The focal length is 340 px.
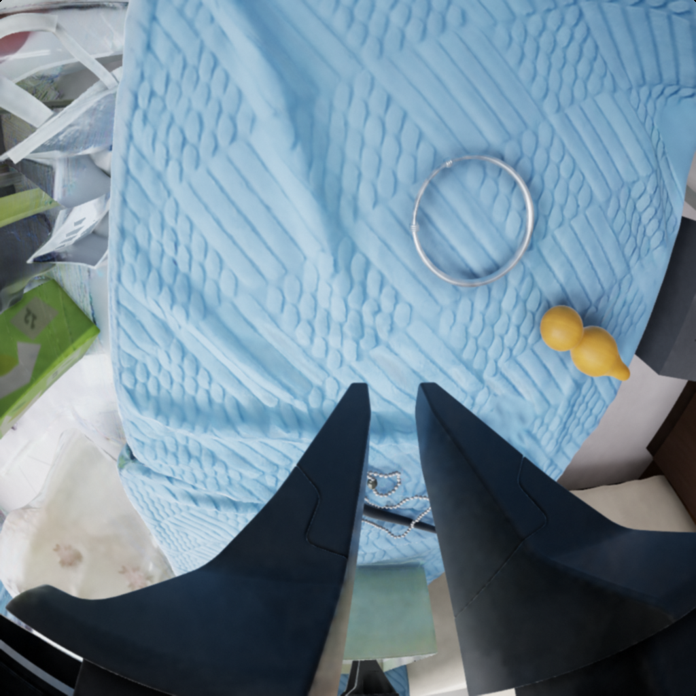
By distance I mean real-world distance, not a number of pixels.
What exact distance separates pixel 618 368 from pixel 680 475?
1.169m

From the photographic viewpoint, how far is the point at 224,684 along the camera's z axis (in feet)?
0.040

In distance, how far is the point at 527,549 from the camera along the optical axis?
0.033 metres

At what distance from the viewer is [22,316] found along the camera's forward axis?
0.431m

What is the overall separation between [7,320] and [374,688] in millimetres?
804

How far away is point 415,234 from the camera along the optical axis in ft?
0.492

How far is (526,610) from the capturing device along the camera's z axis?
31 millimetres

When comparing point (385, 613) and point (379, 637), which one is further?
point (385, 613)

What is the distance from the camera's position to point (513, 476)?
4.7 centimetres

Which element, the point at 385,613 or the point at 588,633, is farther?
the point at 385,613

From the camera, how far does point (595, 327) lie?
0.163m

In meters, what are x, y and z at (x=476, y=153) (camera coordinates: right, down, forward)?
(0.060, -0.091, 0.132)

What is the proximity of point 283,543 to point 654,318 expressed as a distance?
0.345m

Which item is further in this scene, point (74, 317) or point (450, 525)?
point (74, 317)

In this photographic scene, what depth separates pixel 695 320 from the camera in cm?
18.3

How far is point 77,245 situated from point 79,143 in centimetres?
12.9

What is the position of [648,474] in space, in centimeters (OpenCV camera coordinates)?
(125.9, 53.1, 94.7)
